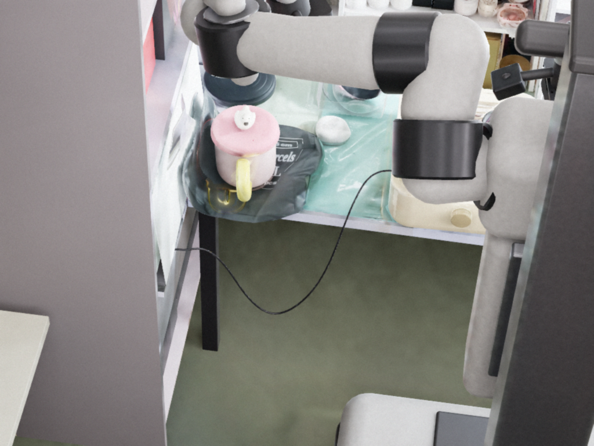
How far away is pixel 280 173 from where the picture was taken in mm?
2388

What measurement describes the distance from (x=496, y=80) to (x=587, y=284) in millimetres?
704

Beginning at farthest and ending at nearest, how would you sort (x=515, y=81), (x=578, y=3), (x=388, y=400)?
(x=388, y=400) → (x=515, y=81) → (x=578, y=3)

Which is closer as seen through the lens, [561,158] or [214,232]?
[561,158]

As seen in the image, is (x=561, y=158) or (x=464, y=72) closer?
(x=561, y=158)

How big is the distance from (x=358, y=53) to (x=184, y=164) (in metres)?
0.635

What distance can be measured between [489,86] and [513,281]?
83.0cm

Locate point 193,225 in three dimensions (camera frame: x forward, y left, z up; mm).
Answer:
(2719, 176, -3)

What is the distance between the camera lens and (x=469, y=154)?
167.3 cm

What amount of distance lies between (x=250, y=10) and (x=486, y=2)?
2.450 ft

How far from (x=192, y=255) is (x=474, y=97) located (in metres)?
1.126

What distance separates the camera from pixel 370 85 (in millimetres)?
1713

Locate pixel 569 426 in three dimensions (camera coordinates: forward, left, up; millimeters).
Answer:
(1725, -293, -219)

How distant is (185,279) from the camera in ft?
8.834

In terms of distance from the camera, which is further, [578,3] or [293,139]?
[293,139]

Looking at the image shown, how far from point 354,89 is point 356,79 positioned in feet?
2.600

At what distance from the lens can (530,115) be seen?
5.536 ft

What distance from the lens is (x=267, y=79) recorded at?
250.5 centimetres

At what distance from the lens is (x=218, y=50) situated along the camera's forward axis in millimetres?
1785

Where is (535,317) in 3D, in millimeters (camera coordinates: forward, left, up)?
(1598, -237, -95)

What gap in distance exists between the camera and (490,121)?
1.716m

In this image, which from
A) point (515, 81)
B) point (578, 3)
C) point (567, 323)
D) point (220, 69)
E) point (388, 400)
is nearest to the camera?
point (578, 3)

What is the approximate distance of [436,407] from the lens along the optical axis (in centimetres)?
235.3
